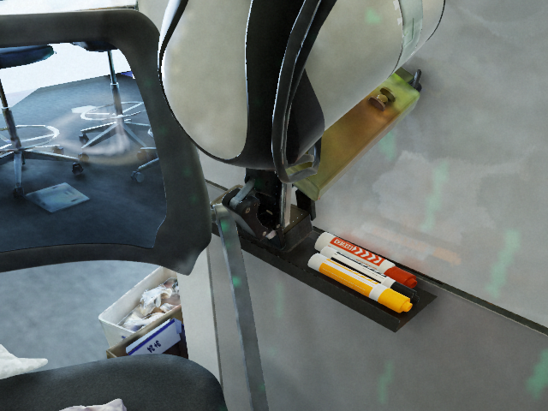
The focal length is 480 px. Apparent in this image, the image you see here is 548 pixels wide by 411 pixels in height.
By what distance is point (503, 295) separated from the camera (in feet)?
1.456

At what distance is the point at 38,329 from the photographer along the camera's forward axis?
178.6cm

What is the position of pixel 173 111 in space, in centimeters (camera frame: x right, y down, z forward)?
(-5.4, -5.0, 25.8)

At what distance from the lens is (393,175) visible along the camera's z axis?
1.588 ft

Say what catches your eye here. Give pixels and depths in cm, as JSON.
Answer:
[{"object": "orange marker", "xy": [367, 283], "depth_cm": 48.6}, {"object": "crumpled trash", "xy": [154, 294], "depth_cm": 171.3}, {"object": "white cloth", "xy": [24, 366], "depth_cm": 59.8}]

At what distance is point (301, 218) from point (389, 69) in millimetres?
279

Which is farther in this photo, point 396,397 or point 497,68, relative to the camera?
point 396,397

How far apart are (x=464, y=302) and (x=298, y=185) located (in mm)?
233

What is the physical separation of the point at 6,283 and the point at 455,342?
6.689 feet

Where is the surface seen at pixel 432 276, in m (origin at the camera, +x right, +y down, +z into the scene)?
(0.162, 0.073, 0.493)

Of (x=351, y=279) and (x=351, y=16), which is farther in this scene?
(x=351, y=279)

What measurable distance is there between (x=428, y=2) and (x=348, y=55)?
0.072m

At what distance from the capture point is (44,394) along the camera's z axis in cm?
59.4

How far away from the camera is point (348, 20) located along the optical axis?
0.234 meters

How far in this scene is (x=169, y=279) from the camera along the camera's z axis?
1874 millimetres

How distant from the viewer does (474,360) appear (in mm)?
491

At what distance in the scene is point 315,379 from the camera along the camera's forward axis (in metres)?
0.706

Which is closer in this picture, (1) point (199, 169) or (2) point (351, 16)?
(2) point (351, 16)
